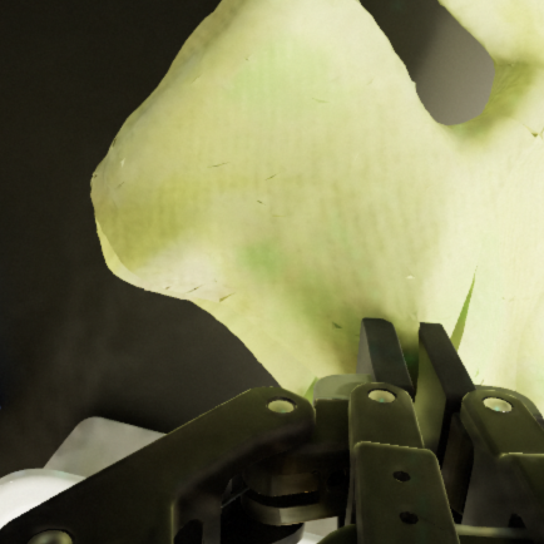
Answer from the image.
shallower of the surface at (x=168, y=80) and the surface at (x=53, y=63): The surface at (x=168, y=80).
more distant of the surface at (x=537, y=188) / the surface at (x=191, y=227): The surface at (x=537, y=188).
the yellow-green cloth located at (x=381, y=198) depth: 7 inches.
depth to the surface at (x=300, y=133): 7 inches.
the yellow-green cloth located at (x=381, y=198) / the surface at (x=168, y=80) distance: 2 inches.
line length the surface at (x=300, y=133) to the surface at (x=543, y=303): 4 inches.
lens-to-surface at (x=366, y=322) distance: 6 inches.
